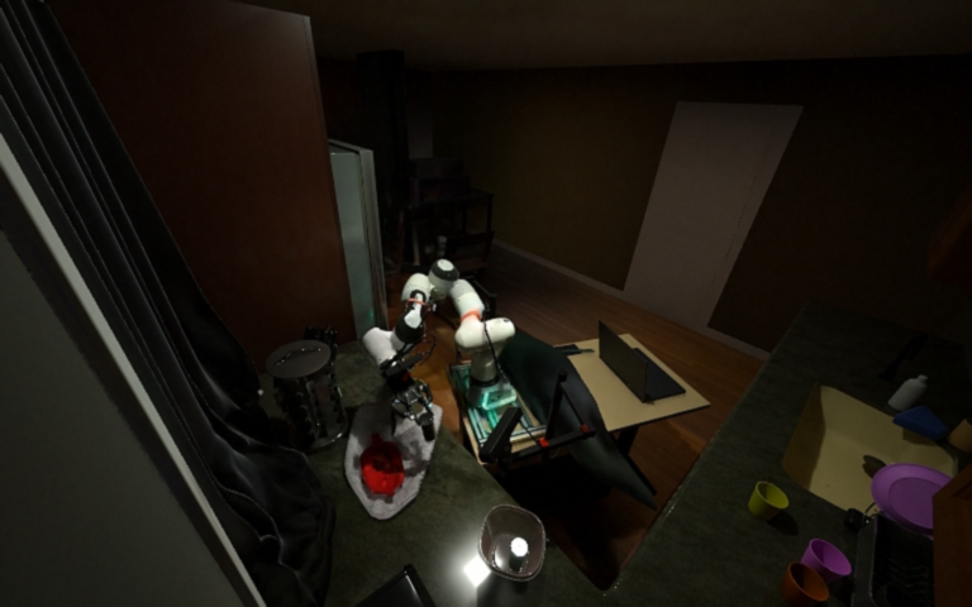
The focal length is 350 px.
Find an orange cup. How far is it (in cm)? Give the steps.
Pixel: (809, 591)
Edge pixels: (787, 603), (817, 573)
Apparent size = sqrt((817 - 787)^2 + (603 - 573)^2) = 42 px
Real size ≈ 10.7 cm
Depth = focal length * real size / apparent size = 350 * 10.7 / 42 = 89.2 cm
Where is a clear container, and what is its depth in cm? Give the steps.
Pixel: (509, 517)
Edge pixels: (479, 531), (543, 552)
Apparent size = sqrt((543 - 479)^2 + (552 - 531)^2) = 67 px
Real size ≈ 17.0 cm
Depth = focal length * real size / apparent size = 350 * 17.0 / 67 = 88.8 cm
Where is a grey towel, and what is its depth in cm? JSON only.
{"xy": [373, 417], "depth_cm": 130.3}
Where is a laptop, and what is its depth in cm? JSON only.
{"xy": [648, 374], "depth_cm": 179.3}
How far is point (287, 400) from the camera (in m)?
1.042
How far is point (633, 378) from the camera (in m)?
1.647
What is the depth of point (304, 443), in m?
1.138
